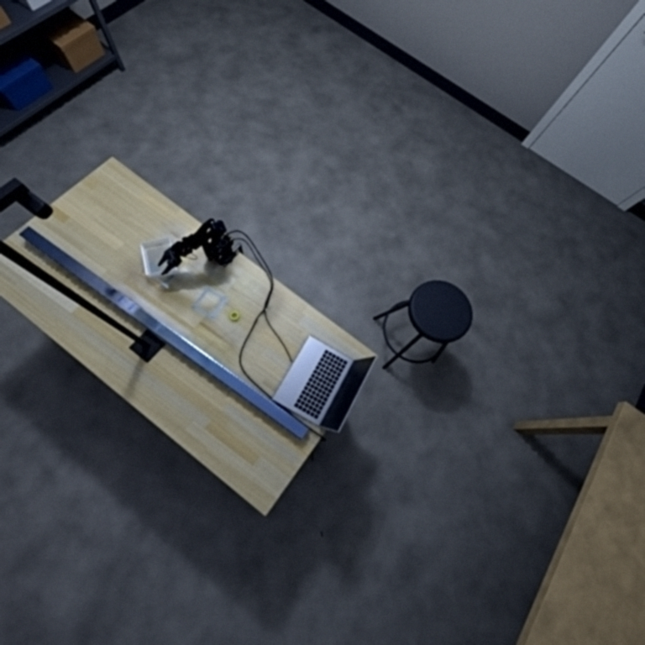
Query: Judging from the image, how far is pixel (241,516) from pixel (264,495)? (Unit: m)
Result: 0.84 meters
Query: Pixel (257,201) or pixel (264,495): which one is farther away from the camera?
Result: pixel (257,201)
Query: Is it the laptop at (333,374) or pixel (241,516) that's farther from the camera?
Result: pixel (241,516)
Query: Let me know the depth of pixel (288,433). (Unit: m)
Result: 1.37 meters
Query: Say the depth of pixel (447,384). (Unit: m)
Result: 2.34 meters
